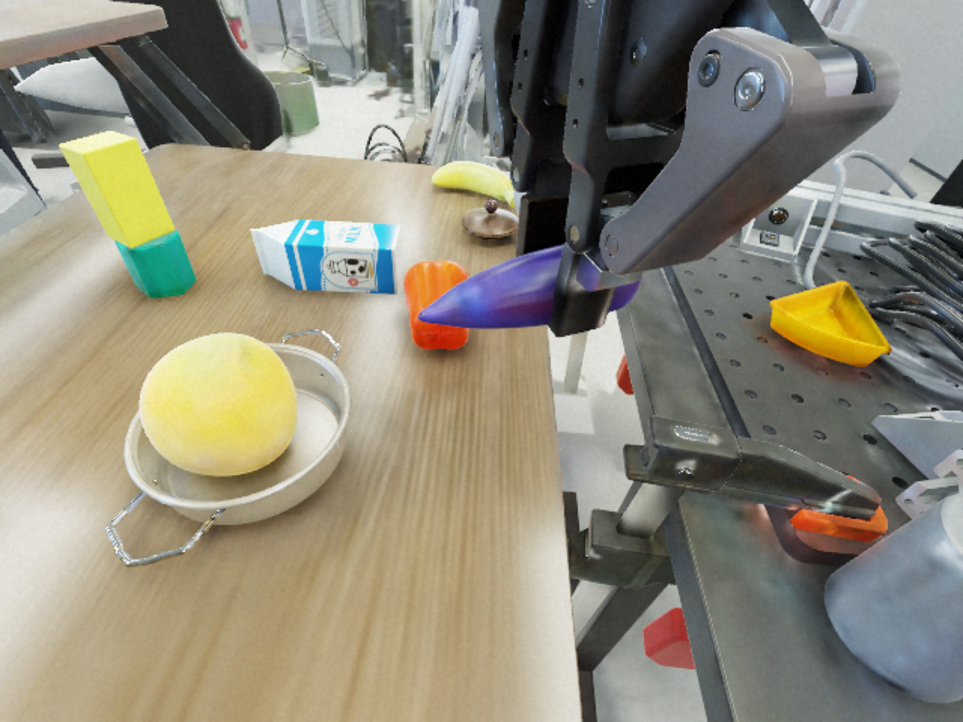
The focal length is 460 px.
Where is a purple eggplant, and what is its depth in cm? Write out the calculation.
Pixel: (509, 298)
Opposite edges: (487, 268), (504, 329)
Apparent size = √((504 - 487)² + (329 - 268)²) = 63 px
True size ≈ 2.3 cm
Distance = focal length · true size / apparent size = 460 · 2.3 / 63 = 16.8 cm
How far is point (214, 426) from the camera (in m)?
0.190
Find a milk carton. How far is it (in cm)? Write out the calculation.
Pixel: (352, 256)
Opposite edges: (257, 252), (403, 259)
Apparent size = √((403 - 257)² + (259 - 252)²) = 146 px
True size ≈ 11.1 cm
Distance = focal length · true size / apparent size = 460 · 11.1 / 146 = 35.0 cm
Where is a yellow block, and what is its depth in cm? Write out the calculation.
Pixel: (128, 220)
Opposite edges: (89, 200), (150, 173)
Apparent size = √((150 - 89)² + (200 - 173)²) = 67 px
True size ≈ 4.2 cm
Distance = focal length · true size / apparent size = 460 · 4.2 / 67 = 28.8 cm
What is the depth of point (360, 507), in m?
0.222
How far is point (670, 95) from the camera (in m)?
0.107
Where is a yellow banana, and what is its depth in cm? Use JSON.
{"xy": [446, 176], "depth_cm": 48.8}
